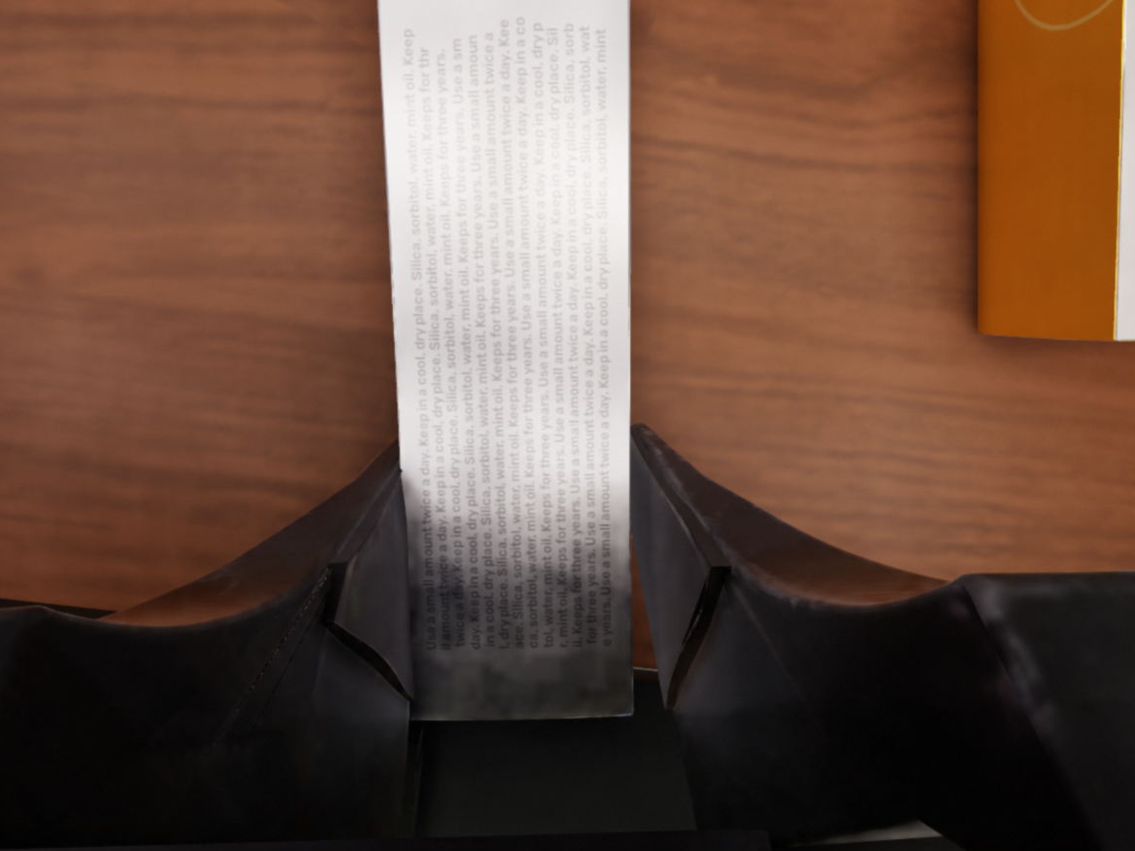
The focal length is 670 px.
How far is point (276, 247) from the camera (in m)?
0.158
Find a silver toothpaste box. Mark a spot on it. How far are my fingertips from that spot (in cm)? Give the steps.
Where the fingertips would meet: at (515, 421), depth ~ 14.4 cm
Silver toothpaste box: at (528, 203), depth ~ 11.5 cm
Forward = object depth - fingertip depth = 11.5 - 14.4 = -2.9 cm
Right of the fingertips ~ 0.3 cm
Down from the fingertips ~ -3.9 cm
Distance = sqrt(forward**2 + right**2 + down**2) = sqrt((-2.9)**2 + 0.3**2 + (-3.9)**2) = 4.9 cm
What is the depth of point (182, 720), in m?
0.048
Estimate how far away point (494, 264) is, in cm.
11.6
